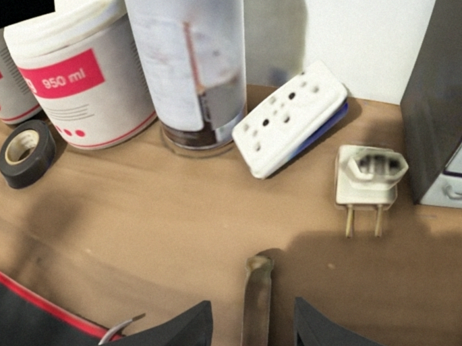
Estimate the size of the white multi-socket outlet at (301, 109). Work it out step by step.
Physical size ≈ 7.4 cm
Endpoints: (242, 156), (339, 81)
Size in the image = √((339 - 242)² + (156 - 81)²) = 123 px
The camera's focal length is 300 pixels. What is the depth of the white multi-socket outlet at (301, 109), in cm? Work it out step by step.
Depth = focal length · physical size / size in the image = 300 · 7.4 / 123 = 18.0 cm
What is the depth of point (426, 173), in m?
0.16
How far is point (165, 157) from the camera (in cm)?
20.0
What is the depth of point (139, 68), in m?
0.18
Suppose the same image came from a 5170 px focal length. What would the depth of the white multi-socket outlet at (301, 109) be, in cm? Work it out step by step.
Depth = focal length · physical size / size in the image = 5170 · 7.4 / 123 = 311.0 cm
